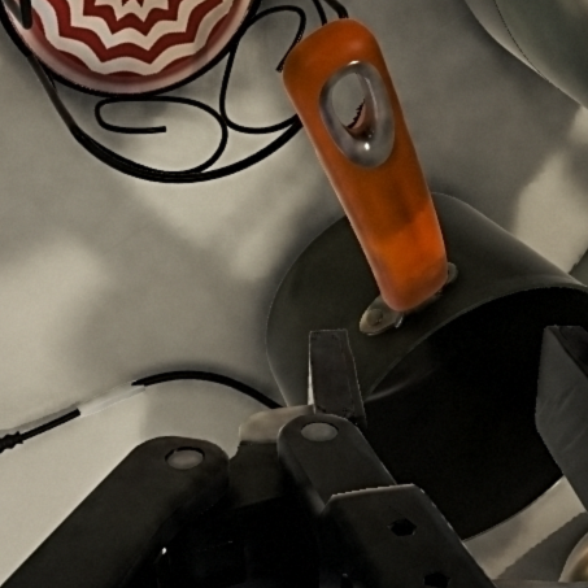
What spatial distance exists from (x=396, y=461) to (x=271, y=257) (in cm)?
14.8

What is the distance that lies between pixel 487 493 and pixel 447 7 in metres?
0.27

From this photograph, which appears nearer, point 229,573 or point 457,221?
point 229,573

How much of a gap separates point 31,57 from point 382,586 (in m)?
0.31

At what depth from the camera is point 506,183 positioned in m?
0.52

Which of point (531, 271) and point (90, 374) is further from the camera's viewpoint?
point (90, 374)

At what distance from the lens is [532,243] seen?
0.56m

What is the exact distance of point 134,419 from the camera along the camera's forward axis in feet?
1.66

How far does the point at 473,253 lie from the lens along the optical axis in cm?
42.9

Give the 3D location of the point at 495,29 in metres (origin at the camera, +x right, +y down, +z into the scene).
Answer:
(0.094, -0.124, 0.426)

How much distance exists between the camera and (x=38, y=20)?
34.1 centimetres

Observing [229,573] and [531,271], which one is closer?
[229,573]

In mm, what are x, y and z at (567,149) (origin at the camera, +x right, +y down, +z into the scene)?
(157, -83, 526)

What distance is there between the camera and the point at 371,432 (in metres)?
0.55

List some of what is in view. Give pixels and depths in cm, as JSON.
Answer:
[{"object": "wire caddy", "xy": [22, 16], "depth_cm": 27.7}]

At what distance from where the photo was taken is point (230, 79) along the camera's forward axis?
16.17 inches

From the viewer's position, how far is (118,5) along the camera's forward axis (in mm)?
351

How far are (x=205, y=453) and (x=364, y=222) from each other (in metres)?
0.19
